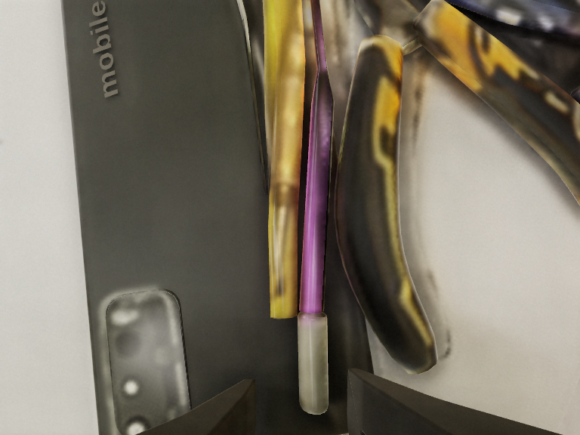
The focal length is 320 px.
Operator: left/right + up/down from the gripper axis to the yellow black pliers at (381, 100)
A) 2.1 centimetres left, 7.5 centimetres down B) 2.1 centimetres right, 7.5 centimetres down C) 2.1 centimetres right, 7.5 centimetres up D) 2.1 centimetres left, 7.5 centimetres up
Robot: C
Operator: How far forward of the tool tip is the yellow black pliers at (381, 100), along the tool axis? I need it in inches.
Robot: 0.3 inches.
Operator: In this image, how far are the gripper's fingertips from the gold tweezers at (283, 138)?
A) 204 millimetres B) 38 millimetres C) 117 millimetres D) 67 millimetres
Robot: D
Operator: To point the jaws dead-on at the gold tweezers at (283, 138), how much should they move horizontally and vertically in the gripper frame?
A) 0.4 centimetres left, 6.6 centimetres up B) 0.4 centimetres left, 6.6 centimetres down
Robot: A
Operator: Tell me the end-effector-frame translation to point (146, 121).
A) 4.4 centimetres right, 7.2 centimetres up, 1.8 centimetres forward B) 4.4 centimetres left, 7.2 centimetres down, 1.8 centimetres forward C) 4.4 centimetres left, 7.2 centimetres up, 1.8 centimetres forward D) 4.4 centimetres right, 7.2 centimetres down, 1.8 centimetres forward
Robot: C
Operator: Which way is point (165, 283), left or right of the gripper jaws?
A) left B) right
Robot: A
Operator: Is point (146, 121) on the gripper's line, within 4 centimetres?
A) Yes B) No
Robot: B
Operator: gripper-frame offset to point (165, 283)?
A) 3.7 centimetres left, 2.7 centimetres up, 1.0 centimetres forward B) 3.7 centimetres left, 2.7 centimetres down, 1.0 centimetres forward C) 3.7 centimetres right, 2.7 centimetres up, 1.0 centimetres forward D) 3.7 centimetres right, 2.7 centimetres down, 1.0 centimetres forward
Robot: A
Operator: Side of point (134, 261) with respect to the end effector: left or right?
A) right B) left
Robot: B
